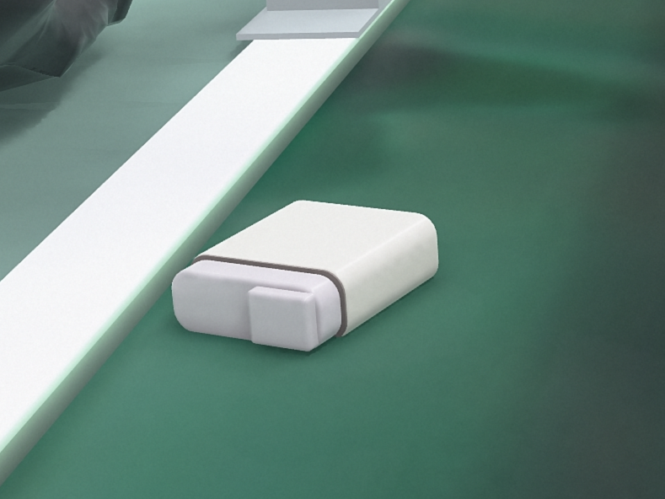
Depth to the white component at (297, 292), please.
47.2 centimetres

i need the depth for the spot at pixel (239, 319)
48.3 centimetres

dist the spot at pixel (240, 297) to the white component at (297, 292)?
1.5 centimetres

For this image, determine the depth of the spot at pixel (260, 279).
47.8 centimetres

How far does the camera sit from the spot at pixel (244, 231)?
50.7 centimetres

What is the depth value of the spot at pixel (437, 264)?
51.2 centimetres

What is the distance between the camera and the spot at pixel (240, 297)?
48.1 centimetres

The spot at pixel (208, 260) is how far from the camera?
49.3 centimetres

